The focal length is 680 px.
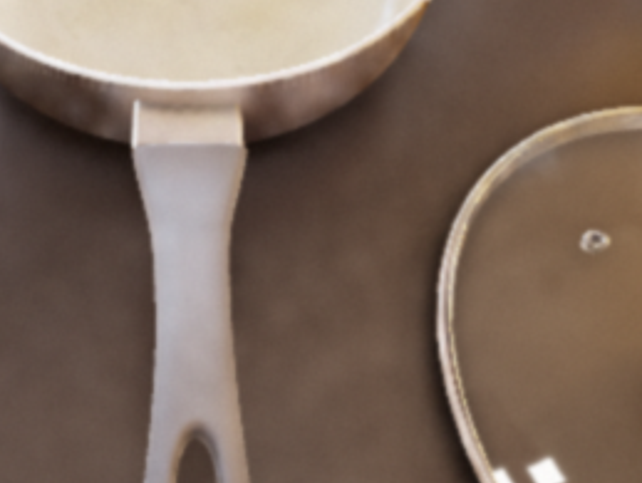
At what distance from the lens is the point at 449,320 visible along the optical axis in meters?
0.29

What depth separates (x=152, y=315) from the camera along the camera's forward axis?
283 millimetres

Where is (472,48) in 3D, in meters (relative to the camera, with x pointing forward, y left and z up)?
(0.389, -0.081, 0.108)

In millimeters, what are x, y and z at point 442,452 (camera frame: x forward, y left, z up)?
(282, -43, -79)

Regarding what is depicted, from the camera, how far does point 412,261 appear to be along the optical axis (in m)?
0.32

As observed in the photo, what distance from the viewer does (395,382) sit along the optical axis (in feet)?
0.96

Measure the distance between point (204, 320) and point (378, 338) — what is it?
11.9cm

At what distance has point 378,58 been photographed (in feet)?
0.99

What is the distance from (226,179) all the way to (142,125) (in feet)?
0.14

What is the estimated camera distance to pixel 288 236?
0.31m

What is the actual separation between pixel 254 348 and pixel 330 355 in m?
0.03

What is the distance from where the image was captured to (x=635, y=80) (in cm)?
39.6

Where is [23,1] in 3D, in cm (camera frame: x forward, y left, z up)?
(34.5, 16.6, 13.5)

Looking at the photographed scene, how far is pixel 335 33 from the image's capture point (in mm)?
372

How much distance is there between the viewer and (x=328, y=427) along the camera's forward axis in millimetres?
278

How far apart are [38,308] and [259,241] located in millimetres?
102
